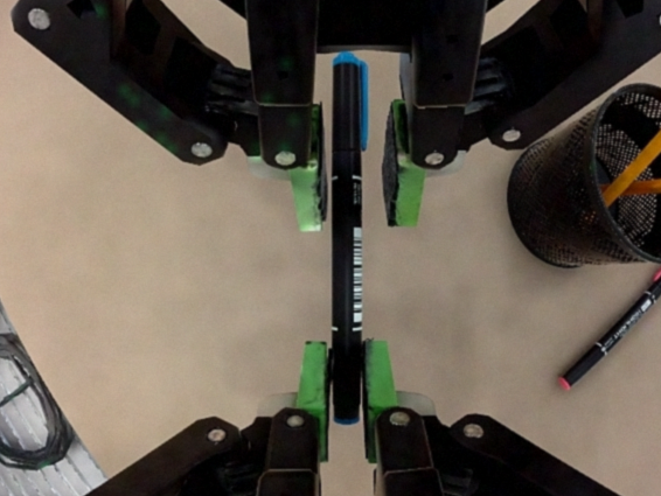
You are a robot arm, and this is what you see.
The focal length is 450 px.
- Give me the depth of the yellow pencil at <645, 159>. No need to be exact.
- From where the picture was taken, the yellow pencil at <645, 159> is about 7 inches away.
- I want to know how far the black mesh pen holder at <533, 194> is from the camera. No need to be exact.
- The depth of the black mesh pen holder at <533, 194> is 9 inches.
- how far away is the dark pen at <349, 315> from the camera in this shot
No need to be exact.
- The dark pen at <349, 315> appears at a camera distance of 6 inches.
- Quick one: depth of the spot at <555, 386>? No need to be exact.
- The camera is separated from the spot at <555, 386> by 10 inches.
